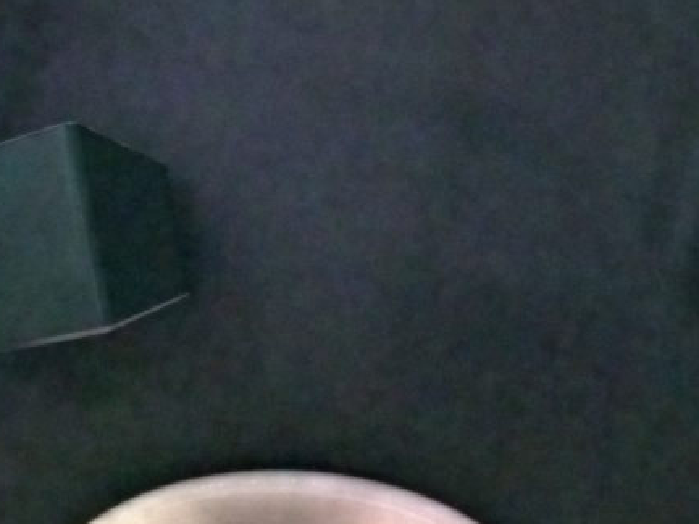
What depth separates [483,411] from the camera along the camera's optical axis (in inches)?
3.57

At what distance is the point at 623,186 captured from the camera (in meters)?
0.09

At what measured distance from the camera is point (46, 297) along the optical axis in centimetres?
5.1

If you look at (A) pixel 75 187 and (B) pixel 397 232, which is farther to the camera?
(B) pixel 397 232

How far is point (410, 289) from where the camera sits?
0.09 m

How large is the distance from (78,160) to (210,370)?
4.6cm

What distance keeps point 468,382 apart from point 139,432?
0.06 metres

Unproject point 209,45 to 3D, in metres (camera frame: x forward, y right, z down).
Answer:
(0.086, -0.022, -0.035)

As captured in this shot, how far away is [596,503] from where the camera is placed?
0.09m

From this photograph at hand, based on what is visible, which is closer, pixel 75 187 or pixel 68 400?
pixel 75 187

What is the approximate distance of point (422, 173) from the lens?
89 millimetres

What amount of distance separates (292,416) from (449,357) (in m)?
0.03

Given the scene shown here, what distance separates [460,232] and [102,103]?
0.06m

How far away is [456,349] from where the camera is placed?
0.296ft

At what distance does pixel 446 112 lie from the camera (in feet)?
0.29

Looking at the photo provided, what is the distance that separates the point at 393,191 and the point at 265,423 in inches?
1.65

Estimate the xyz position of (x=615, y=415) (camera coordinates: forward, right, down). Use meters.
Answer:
(0.092, 0.047, 0.027)

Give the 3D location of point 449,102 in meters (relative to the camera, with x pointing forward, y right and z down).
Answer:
(0.088, 0.016, -0.025)

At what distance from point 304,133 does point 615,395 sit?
2.72 inches

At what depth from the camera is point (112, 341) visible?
87 millimetres
